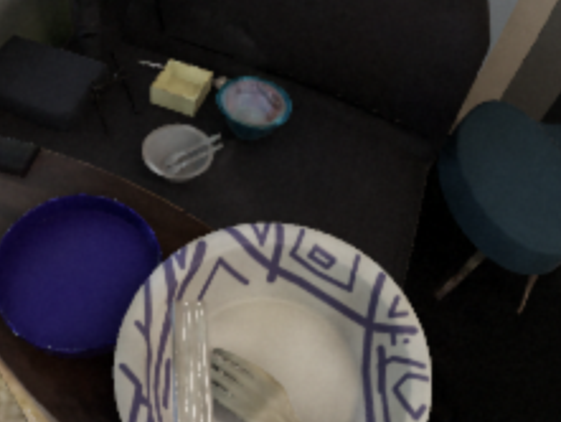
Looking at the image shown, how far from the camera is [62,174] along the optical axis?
28.3cm

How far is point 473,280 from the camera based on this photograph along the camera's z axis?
164.8 cm

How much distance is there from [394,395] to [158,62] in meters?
1.309

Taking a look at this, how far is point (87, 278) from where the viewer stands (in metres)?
0.248

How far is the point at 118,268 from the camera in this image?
0.837 feet

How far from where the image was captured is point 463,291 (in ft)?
5.300

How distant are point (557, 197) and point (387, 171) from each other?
0.533 m

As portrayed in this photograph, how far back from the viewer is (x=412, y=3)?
3.720 ft

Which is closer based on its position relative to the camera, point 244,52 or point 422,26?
point 422,26

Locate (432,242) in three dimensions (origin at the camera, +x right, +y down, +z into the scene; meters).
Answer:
(0.540, 0.107, 1.695)

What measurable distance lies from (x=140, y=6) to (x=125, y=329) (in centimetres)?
131.0

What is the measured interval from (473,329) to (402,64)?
0.875 metres

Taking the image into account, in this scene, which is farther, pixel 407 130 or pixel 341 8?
pixel 407 130

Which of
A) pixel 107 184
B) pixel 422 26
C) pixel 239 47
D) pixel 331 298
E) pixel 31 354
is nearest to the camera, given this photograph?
pixel 31 354

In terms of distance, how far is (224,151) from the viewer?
122.1 cm

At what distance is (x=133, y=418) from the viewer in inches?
7.26

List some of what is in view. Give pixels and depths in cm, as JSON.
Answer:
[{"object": "chair", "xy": [498, 204], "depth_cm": 122.4}, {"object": "white bowl", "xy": [178, 136], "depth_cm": 116.0}, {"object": "utensil", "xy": [247, 400], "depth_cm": 20.7}]

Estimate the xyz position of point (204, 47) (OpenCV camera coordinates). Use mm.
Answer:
(-201, -462, 1332)
